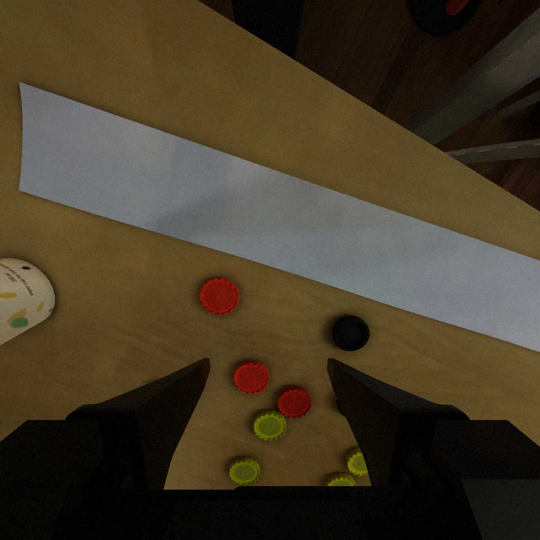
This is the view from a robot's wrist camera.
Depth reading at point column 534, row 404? ~20.6 cm
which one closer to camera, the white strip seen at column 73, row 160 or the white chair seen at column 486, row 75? The white strip
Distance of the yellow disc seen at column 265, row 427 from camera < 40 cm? Yes
